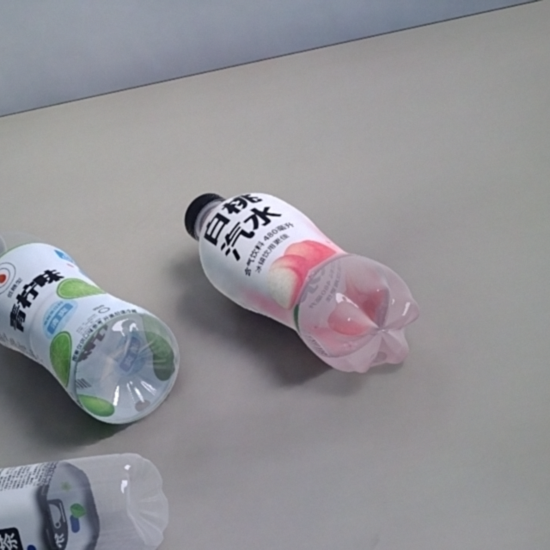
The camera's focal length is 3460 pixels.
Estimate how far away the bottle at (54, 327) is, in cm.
209.7
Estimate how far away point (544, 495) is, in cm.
185.8
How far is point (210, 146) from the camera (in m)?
2.263
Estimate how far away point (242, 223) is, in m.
2.055
